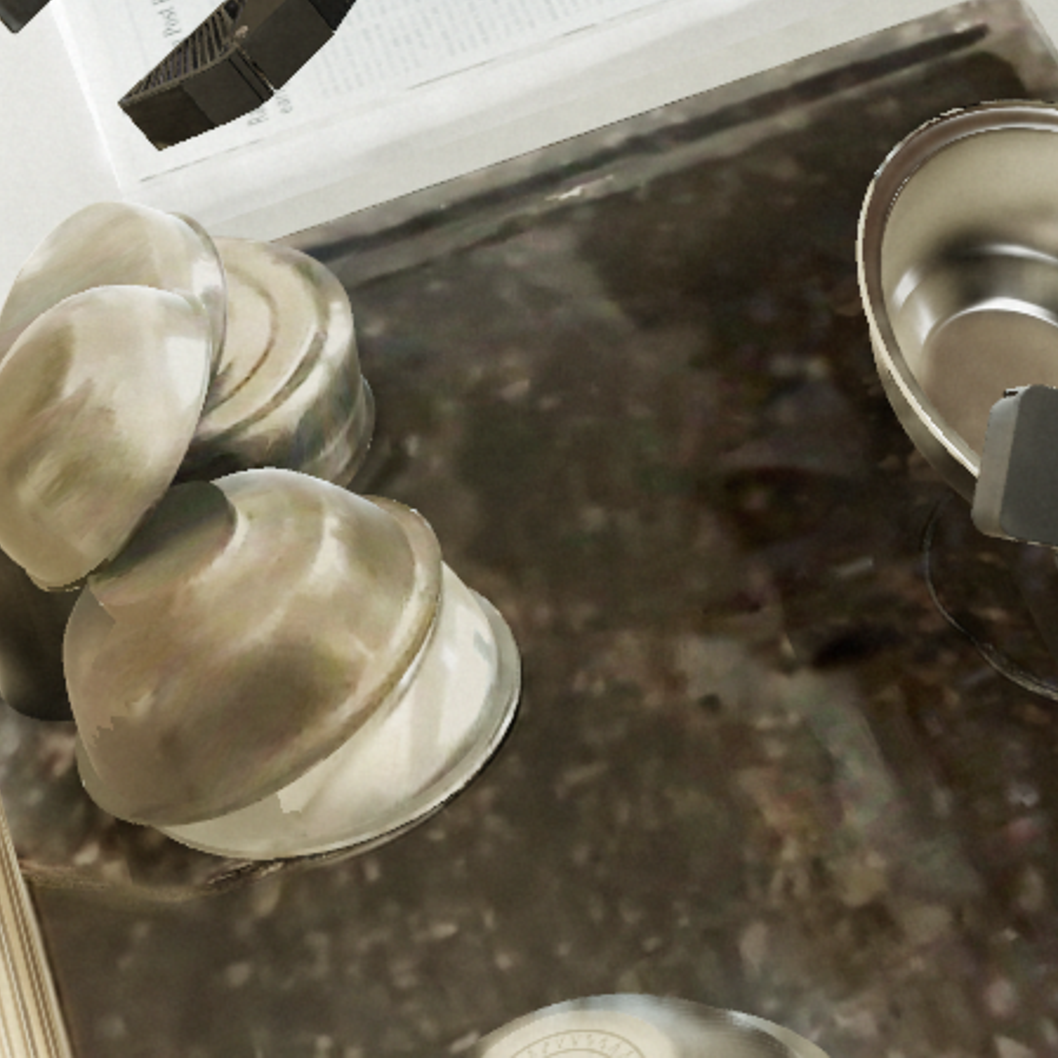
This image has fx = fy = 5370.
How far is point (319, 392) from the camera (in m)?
2.06
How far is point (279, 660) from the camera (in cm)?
191.0
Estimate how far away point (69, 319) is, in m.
1.95
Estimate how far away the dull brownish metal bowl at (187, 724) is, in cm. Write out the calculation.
Real size: about 14.9 cm
Edge pixels: (93, 800), (366, 495)
Apparent size = sqrt((366 - 93)^2 + (800 - 495)^2) = 409 px
Distance from the camera = focal length * real size / apparent size = 5370 * 14.9 / 409 = 195.6 cm
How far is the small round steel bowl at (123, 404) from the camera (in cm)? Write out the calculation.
Real size: about 10.5 cm
Edge pixels: (104, 288), (104, 570)
Apparent size = 570 - 288 = 282 px
Distance from the camera = focal length * real size / apparent size = 5370 * 10.5 / 282 = 199.9 cm
